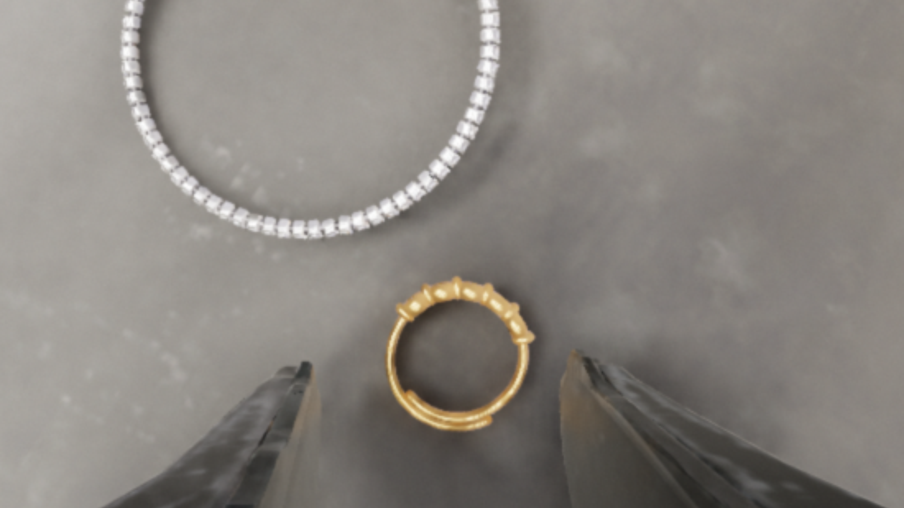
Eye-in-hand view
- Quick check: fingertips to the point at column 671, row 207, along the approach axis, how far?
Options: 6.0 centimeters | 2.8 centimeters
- 2.8 centimeters
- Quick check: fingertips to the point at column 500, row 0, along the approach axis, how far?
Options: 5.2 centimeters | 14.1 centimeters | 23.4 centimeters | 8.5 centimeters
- 5.2 centimeters
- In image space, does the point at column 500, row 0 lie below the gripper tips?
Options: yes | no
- no
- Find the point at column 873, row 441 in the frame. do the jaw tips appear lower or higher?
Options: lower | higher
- higher
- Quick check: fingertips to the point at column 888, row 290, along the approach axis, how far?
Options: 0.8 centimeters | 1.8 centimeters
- 1.8 centimeters
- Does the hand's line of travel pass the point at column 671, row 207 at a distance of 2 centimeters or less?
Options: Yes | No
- No
